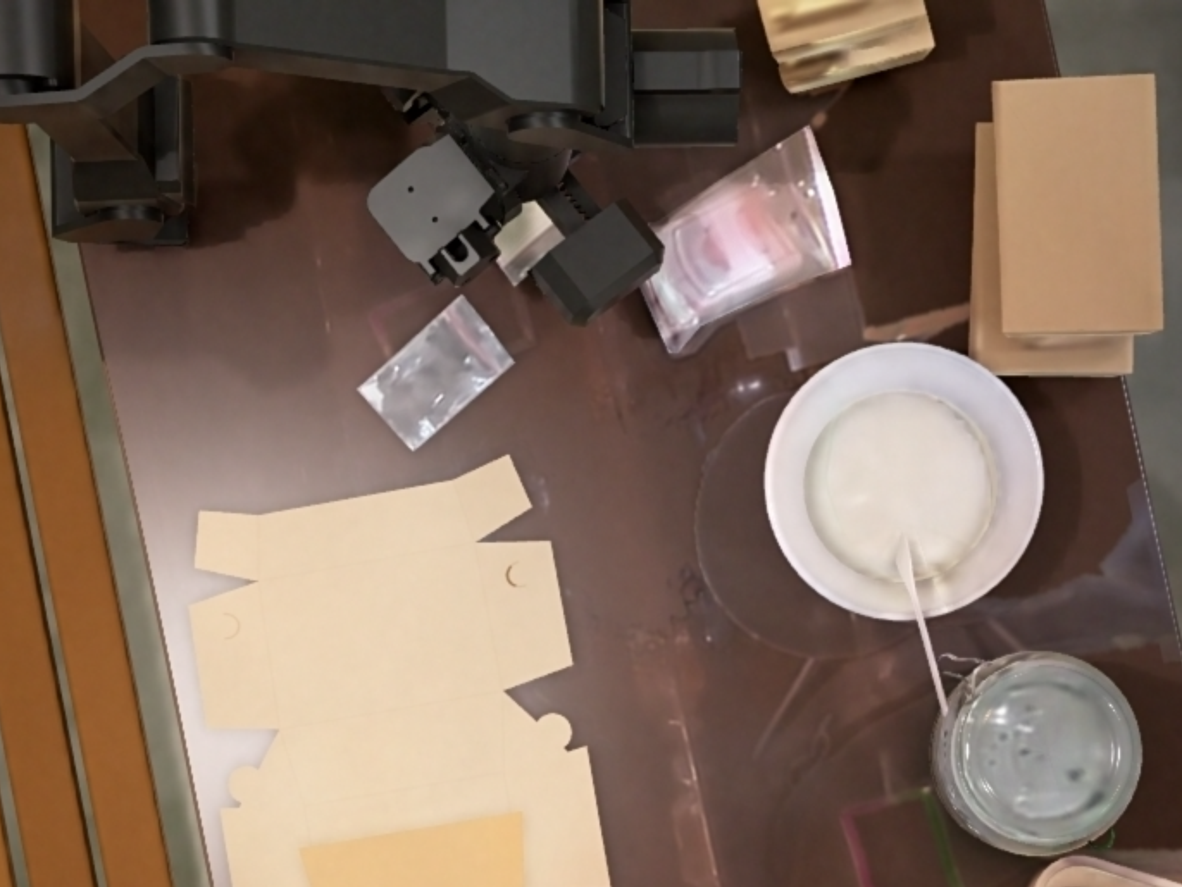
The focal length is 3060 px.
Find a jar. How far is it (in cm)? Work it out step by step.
Position in the image: (1051, 755)
Opposite edges: (929, 753), (1142, 753)
Apparent size = 1142 − 929 = 213 px
Actual size ≈ 11.3 cm
Depth = focal length × actual size ÷ apparent size = 3060 × 11.3 ÷ 213 = 162.3 cm
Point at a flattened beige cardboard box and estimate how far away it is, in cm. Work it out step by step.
Position in the image: (347, 651)
Opposite edges: (223, 728), (547, 674)
Apparent size = √((547 − 223)² + (728 − 674)²) = 328 px
Actual size ≈ 18.4 cm
Depth = focal length × actual size ÷ apparent size = 3060 × 18.4 ÷ 328 = 171.7 cm
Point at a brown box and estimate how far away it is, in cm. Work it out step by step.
Position in the image: (1098, 283)
Opposite edges: (1073, 77), (1083, 335)
Apparent size = √((1083 − 1073)² + (335 − 77)²) = 258 px
Actual size ≈ 13.3 cm
Depth = focal length × actual size ÷ apparent size = 3060 × 13.3 ÷ 258 = 157.7 cm
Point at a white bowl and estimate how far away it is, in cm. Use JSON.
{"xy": [783, 496], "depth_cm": 164.0}
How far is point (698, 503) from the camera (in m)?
1.69
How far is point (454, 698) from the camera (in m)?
1.70
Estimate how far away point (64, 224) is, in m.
1.64
